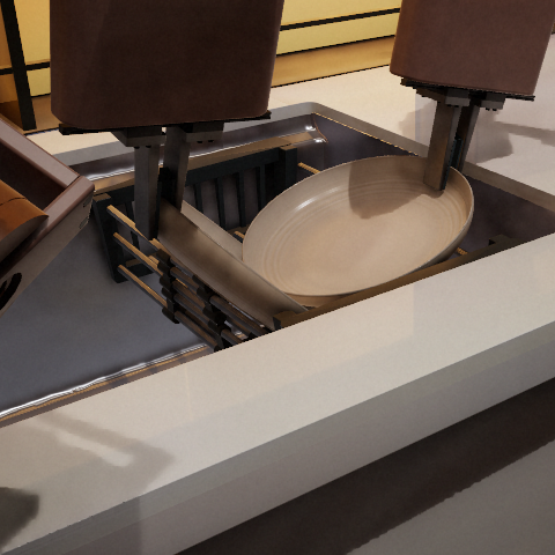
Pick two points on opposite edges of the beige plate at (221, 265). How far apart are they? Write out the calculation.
Actual size: about 10.7 cm
Edge pixels: (159, 212), (283, 312)
Size in pixels = sqrt((283 - 159)^2 + (312 - 212)^2) = 159 px
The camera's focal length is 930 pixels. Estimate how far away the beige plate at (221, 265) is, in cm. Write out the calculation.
Distance from the camera = focal length * actual size / size in pixels = 930 * 10.7 / 159 = 62.6 cm
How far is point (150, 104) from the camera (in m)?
0.564
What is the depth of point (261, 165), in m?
0.939
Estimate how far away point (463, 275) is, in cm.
60.7
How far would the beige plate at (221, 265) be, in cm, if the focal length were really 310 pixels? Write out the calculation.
Distance from the camera = focal length * actual size / size in pixels = 310 * 10.7 / 159 = 20.9 cm
